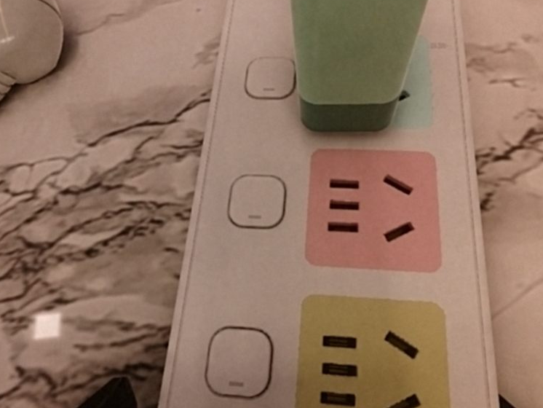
What's farther from the viewpoint: the point at (532,196) or the point at (100,111)?
the point at (100,111)
camera distance: the point at (193,322) less than the point at (145,377)?
yes
What's the camera's distance to the point at (418,173)? (Unit: cm)
about 9.8 centimetres
What is the Euclidean distance between the point at (52,315) and the point at (145,377)? (Unit: cm)
about 4.1 centimetres
The point at (52,315) is how far from the camera? (Unit: cm)
about 12.5 centimetres
Report the depth value at the point at (401,246). (Unit: cm)
about 9.1 centimetres
